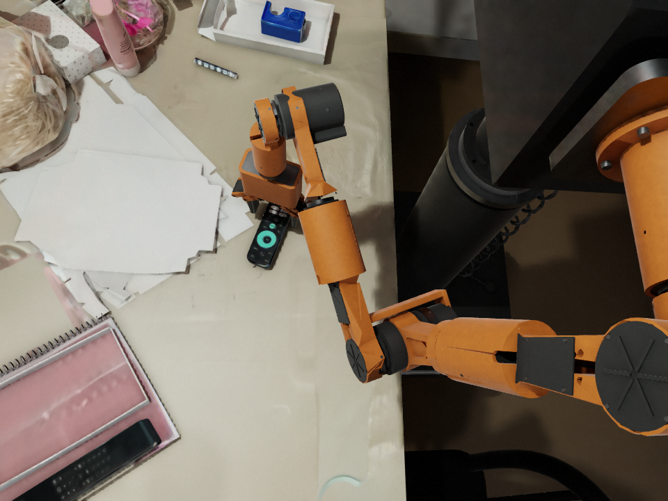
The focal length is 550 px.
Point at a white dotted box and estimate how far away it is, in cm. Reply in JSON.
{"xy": [46, 20], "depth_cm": 99.6}
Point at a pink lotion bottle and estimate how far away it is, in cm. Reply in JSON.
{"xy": [118, 44], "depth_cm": 94.8}
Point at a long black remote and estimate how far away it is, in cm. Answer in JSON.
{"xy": [100, 467], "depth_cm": 79.3}
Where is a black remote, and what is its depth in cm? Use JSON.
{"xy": [271, 223], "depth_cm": 96.8}
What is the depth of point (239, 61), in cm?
108.9
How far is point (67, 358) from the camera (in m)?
0.845
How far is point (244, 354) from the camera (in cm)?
90.3
